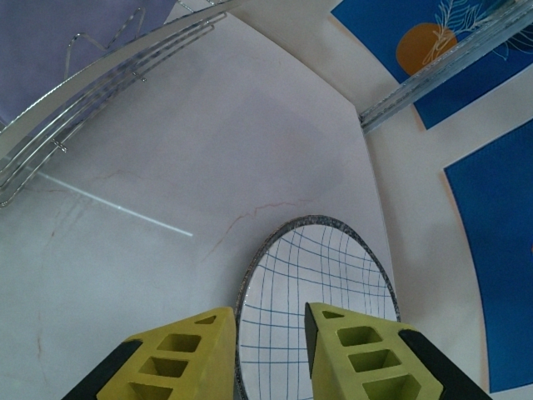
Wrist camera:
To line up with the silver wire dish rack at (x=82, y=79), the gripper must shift left.
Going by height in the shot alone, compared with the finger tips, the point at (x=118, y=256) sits higher.
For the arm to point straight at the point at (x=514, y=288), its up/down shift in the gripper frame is 16 centimetres down.
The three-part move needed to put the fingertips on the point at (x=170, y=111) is 10 centimetres to the left, 5 centimetres up and 21 centimetres forward.
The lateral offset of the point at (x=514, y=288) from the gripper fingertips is 38 centimetres to the right.
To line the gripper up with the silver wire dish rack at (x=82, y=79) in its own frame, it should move 8 centimetres to the left and 9 centimetres up.
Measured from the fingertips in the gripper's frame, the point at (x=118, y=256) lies 11 centimetres to the left, 3 centimetres down and 8 centimetres forward.
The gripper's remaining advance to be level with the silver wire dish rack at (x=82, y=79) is 4 centimetres.
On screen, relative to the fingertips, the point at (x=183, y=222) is higher.
